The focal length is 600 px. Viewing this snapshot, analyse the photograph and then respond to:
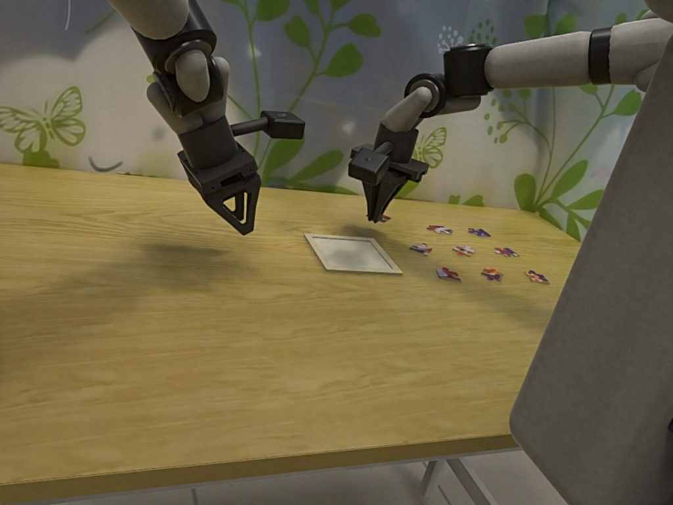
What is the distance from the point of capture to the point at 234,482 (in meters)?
0.497

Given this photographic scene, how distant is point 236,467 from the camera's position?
17.61 inches

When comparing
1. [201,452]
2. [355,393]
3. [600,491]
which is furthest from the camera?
[355,393]

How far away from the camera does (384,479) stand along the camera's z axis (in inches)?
58.90

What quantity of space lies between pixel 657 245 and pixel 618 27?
461 millimetres

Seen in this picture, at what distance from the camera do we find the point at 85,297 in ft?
1.950

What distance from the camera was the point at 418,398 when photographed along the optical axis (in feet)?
1.853

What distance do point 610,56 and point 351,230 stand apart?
420 millimetres

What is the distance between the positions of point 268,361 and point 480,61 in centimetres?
45.9

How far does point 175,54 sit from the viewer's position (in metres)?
0.528

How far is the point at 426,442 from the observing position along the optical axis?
0.511 m

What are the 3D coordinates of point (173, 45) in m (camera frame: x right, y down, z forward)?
(-0.141, -0.179, 0.520)

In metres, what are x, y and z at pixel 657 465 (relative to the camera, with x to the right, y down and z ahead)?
(0.185, 0.123, 0.346)

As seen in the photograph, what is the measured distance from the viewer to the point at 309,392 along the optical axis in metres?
0.537

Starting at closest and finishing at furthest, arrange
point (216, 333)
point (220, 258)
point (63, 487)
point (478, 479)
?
point (63, 487), point (216, 333), point (220, 258), point (478, 479)

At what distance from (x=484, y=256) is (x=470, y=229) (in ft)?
0.355

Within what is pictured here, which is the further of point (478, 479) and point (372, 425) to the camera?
point (478, 479)

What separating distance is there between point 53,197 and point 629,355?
0.715 m

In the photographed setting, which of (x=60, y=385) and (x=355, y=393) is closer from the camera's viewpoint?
(x=60, y=385)

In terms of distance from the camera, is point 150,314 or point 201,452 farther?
point 150,314

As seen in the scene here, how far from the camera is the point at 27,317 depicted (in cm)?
54.5

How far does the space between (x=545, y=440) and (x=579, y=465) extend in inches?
1.12

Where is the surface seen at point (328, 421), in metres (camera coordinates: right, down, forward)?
(-0.007, 0.143, 0.507)
